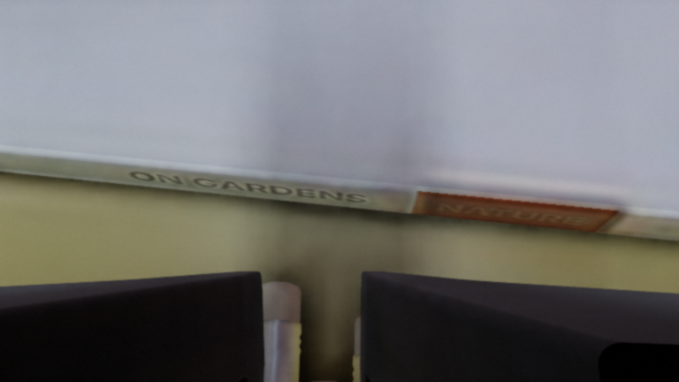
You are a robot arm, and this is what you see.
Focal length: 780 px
<question>depth from camera for the point at (x=331, y=159)</question>
<answer>0.115 meters.</answer>
<question>Compute the depth of the point at (x=283, y=277) in camera coordinates.</question>
<answer>0.123 meters.</answer>
<question>Give an estimate of the distance between the point at (x=204, y=49) and the point at (x=56, y=142).</question>
<answer>0.027 meters.</answer>
<question>If I drew a straight line from the point at (x=207, y=127) to the point at (x=596, y=238), how long would it be?</question>
<answer>0.064 meters.</answer>
<question>At what distance from the camera does the point at (x=204, y=49) appear?</question>
<answer>0.121 meters.</answer>
